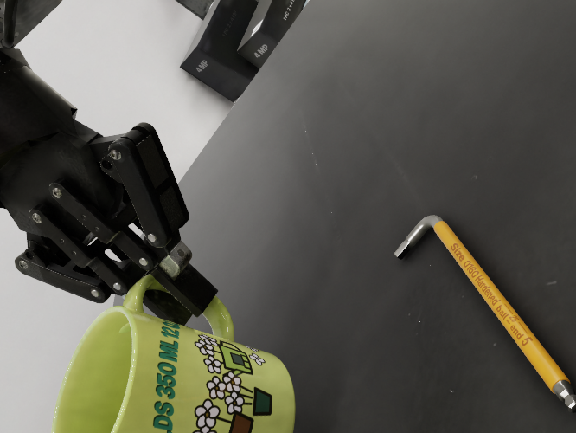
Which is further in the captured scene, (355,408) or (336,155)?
(336,155)

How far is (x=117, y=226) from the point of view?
34.3 centimetres

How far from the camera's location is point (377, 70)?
54.4cm

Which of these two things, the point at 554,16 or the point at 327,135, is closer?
the point at 554,16

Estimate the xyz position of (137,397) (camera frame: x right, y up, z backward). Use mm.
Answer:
(-65, -79, -274)

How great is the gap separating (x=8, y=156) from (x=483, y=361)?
9.81 inches

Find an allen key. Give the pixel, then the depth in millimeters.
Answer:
[490,293], 283 millimeters

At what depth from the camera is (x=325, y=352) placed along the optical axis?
0.39 m

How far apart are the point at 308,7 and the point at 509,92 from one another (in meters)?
0.53

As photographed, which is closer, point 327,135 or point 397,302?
point 397,302

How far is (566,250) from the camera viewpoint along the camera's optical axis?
0.27 m

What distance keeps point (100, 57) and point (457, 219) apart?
1.15m

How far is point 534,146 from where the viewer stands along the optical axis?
32.3cm

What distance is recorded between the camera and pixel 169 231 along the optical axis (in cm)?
33.7

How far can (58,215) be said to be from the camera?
13.98 inches

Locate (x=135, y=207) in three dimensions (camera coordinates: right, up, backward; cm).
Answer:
(-7.9, 0.5, -33.0)

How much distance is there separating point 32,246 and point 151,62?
42.63 inches

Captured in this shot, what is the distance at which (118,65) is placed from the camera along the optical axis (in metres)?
1.35
